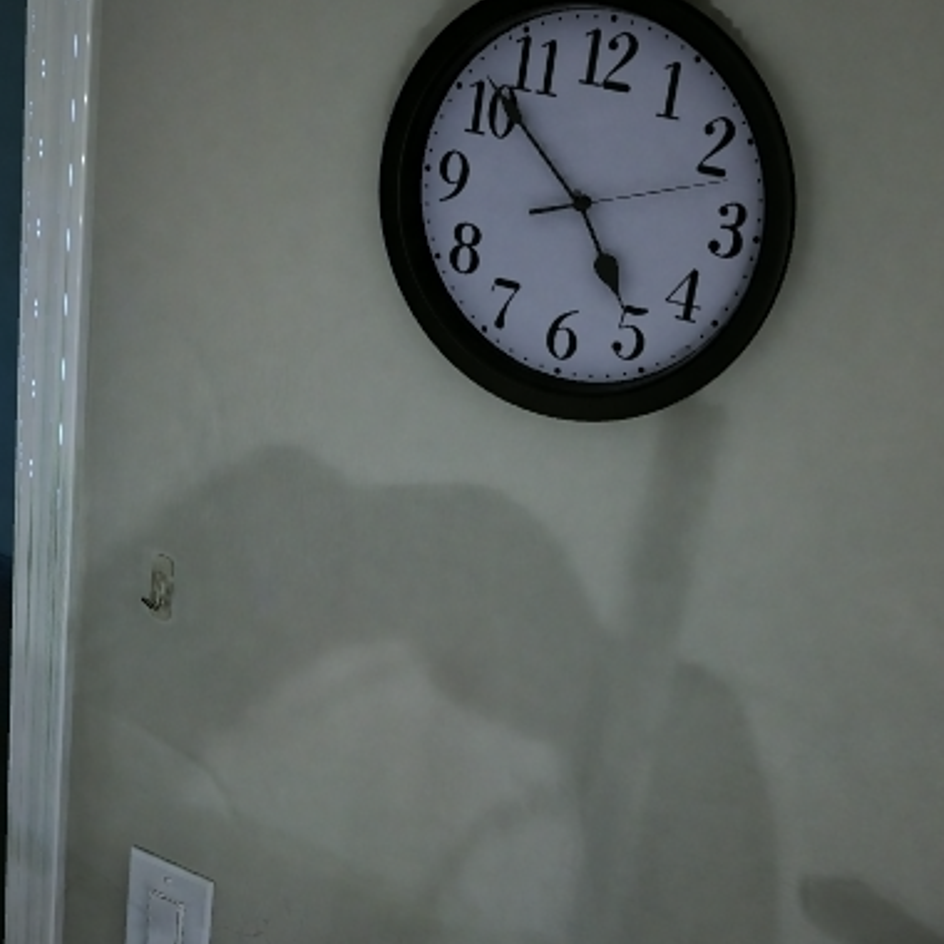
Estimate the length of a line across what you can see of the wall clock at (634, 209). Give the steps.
Actual span ≈ 24.8 cm
Opposite edges: (380, 209), (797, 209)
Apparent span = 797 - 380 = 417 px
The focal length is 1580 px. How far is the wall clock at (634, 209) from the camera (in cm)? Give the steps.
Depth = focal length * actual span / apparent span = 1580 * 24.8 / 417 = 94.0 cm
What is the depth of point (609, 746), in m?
1.027
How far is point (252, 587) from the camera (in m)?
1.131
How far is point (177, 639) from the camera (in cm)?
117.9
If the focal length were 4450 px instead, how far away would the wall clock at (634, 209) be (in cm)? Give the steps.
Depth = focal length * actual span / apparent span = 4450 * 24.8 / 417 = 264.7 cm
